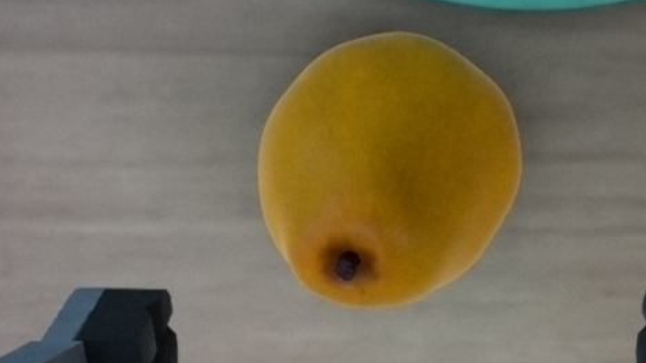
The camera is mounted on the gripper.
whats the distance to the surface at (346, 260) from the gripper fingers
Answer: ~4.7 cm.
whats the distance to the orange yellow fruit at pixel (434, 160) from the gripper fingers
Answer: ~6.1 cm.
whats the distance to the surface at (106, 34) from the gripper fingers
Answer: ~15.3 cm.
whats the distance to the surface at (468, 232) from the gripper fingers
Answer: ~6.6 cm.
